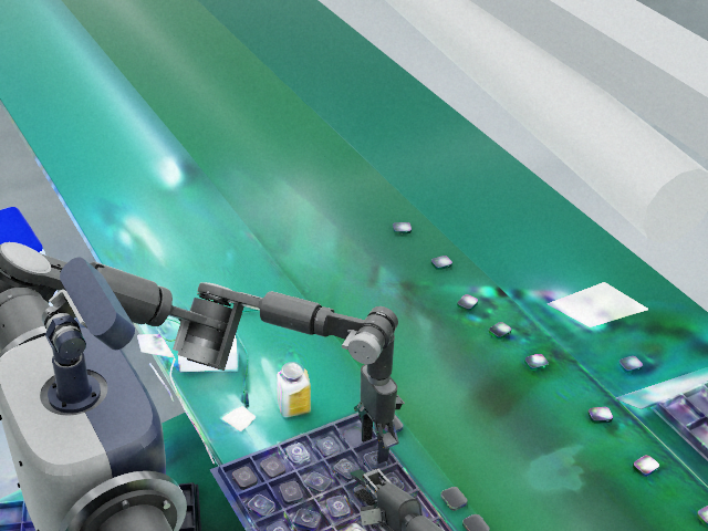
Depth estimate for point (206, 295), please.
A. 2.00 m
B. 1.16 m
A. 2.00 m

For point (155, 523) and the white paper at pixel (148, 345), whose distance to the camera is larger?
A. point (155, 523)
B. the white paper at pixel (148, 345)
B. the white paper at pixel (148, 345)

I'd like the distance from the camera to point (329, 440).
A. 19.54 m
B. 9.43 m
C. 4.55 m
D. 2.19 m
D. 2.19 m

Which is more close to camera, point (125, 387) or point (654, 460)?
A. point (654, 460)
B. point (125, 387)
B. point (125, 387)

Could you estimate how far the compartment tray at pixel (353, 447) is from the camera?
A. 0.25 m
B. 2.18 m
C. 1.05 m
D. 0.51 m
B. 2.18 m

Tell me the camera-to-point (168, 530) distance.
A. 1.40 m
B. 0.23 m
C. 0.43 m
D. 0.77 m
A. 1.40 m

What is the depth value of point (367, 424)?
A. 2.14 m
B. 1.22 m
A. 2.14 m

